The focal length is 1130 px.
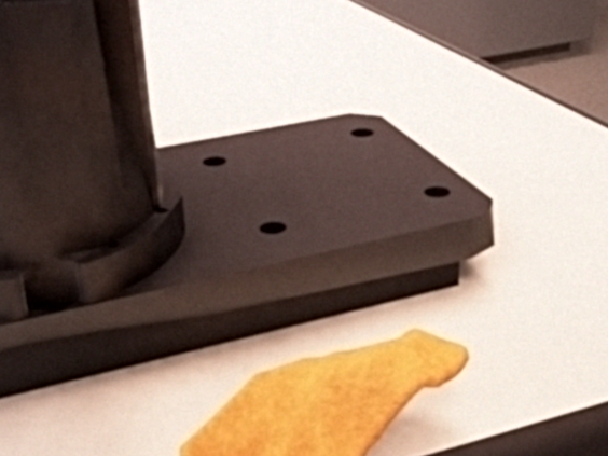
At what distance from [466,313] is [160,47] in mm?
212

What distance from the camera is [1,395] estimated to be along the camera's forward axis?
0.725 feet

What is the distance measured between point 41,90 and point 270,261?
0.191ft

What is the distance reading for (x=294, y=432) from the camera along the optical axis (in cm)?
19.3

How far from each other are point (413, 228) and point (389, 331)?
0.023 metres

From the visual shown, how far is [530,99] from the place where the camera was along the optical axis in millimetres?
355

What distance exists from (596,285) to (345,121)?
0.268ft

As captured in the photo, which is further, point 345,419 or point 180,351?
point 180,351

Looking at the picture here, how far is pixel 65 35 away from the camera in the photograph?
20.0cm

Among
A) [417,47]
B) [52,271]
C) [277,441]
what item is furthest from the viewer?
[417,47]

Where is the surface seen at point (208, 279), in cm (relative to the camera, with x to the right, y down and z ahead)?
(-1.9, 1.0, 22.5)

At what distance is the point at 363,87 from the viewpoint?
37.0cm

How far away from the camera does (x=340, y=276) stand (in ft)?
0.779

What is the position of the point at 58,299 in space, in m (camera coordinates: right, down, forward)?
(-0.048, 0.014, 0.219)

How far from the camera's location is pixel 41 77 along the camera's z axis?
0.202 meters

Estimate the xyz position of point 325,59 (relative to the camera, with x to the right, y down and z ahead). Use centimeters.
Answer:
(0.7, -5.9, 39.7)

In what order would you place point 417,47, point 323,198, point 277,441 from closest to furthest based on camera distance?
point 277,441, point 323,198, point 417,47

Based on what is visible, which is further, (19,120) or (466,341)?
(466,341)

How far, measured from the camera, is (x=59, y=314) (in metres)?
0.216

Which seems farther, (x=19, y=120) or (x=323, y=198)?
(x=323, y=198)

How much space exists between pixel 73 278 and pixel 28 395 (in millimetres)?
26

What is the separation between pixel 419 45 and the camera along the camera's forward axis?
40.7 centimetres

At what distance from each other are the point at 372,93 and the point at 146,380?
0.550 feet
